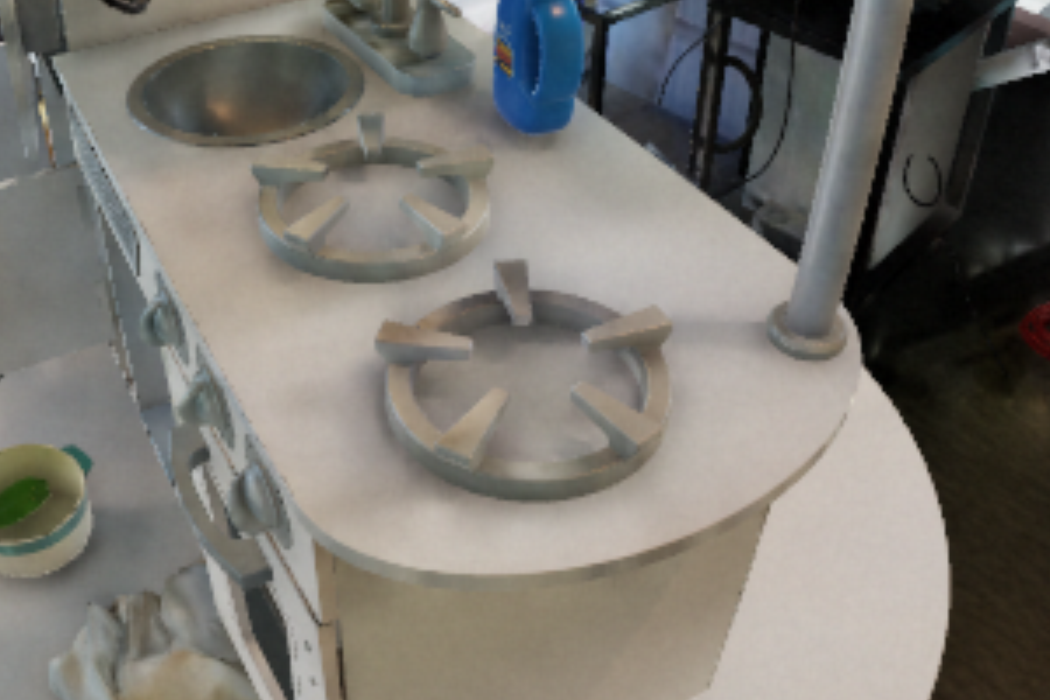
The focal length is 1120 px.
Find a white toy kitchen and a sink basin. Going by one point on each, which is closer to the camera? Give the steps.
White toy kitchen: at (533, 516), depth: about 44.7 cm
Sink basin: at (250, 96), depth: about 83.6 cm
Depths: 44.7 < 83.6
Answer: white toy kitchen
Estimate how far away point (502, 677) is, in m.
0.609
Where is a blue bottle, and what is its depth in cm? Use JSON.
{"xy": [533, 12], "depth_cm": 65.1}
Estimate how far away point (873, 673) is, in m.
0.845
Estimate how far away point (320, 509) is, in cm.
45.2
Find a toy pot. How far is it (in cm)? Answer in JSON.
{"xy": [68, 533], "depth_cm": 94.7}
